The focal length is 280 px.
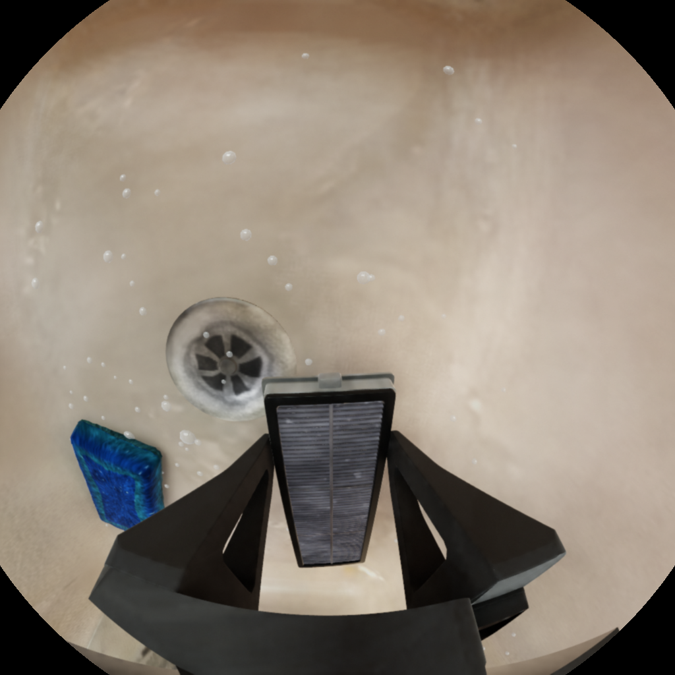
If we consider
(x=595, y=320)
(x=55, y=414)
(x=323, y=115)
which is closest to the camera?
(x=595, y=320)

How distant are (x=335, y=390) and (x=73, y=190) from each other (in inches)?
6.30

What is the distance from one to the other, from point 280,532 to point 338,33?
319 millimetres

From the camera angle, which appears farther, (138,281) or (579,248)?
(138,281)

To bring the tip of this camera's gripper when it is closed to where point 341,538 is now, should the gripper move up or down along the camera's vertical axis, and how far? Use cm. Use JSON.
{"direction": "down", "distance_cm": 7.1}

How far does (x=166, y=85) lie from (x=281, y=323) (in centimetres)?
13.2

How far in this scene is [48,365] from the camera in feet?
0.35

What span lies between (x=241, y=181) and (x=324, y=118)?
0.146 feet

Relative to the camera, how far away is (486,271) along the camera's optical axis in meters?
0.11

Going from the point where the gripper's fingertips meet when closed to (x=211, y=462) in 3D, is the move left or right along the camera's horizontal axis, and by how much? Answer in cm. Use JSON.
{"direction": "left", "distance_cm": 7.7}

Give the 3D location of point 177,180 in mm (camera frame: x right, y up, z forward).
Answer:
(-70, 69, 96)

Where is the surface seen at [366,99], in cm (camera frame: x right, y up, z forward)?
(1.3, 10.2, 9.0)

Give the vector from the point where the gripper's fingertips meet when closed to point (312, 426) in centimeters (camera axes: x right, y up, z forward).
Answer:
(-0.6, 1.2, -1.1)

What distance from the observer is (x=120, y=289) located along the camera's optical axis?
109mm

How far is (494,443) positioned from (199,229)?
161mm

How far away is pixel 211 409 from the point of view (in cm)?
13.8

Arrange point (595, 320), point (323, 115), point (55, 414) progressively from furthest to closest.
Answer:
point (55, 414) → point (323, 115) → point (595, 320)

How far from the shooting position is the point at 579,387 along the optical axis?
67 millimetres

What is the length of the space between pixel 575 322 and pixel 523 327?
0.03 metres

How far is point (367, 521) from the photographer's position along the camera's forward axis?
127 mm

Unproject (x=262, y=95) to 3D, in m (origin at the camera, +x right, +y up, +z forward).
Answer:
(-0.032, 0.103, 0.086)

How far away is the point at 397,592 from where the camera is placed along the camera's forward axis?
0.535ft

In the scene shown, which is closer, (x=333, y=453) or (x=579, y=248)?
(x=579, y=248)

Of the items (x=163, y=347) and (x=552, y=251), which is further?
(x=163, y=347)

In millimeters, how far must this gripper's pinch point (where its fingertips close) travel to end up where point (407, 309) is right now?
69

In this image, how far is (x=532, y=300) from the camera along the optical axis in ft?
0.30

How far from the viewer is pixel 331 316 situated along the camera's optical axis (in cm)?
12.8
